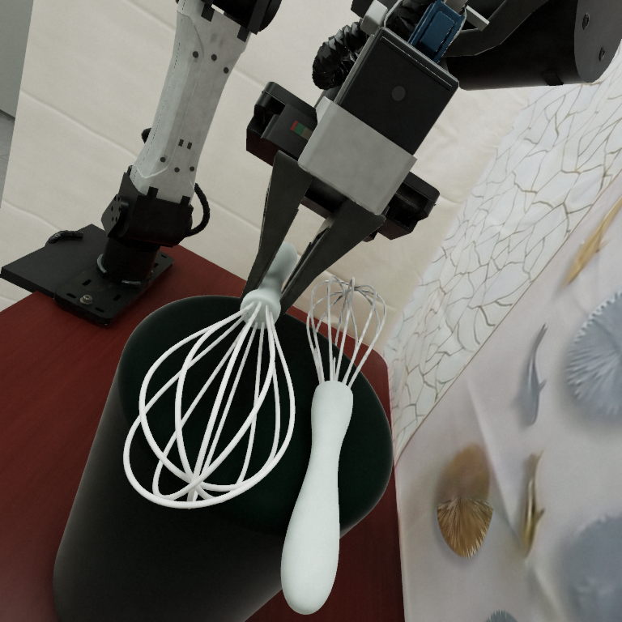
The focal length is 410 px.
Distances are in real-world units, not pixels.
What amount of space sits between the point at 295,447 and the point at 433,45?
0.170m

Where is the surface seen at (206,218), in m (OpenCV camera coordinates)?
(-0.150, -0.132, 0.584)

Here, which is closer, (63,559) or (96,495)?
(96,495)

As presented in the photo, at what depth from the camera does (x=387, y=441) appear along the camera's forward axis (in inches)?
9.29

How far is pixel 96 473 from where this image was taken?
0.206 m

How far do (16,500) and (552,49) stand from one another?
16.97 inches

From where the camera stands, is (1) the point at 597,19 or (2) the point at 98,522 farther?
(2) the point at 98,522

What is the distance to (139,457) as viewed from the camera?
0.171 metres

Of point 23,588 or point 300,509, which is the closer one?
point 300,509

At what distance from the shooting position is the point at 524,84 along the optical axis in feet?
0.628

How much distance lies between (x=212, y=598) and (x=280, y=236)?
18.2 cm

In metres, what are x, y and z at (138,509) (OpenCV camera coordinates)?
(-0.076, 0.087, 0.181)

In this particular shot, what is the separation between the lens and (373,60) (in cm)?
11.9

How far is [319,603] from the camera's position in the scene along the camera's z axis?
0.137 m

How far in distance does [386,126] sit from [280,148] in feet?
0.263

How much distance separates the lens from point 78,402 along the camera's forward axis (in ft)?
1.306

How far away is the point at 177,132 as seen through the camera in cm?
43.3
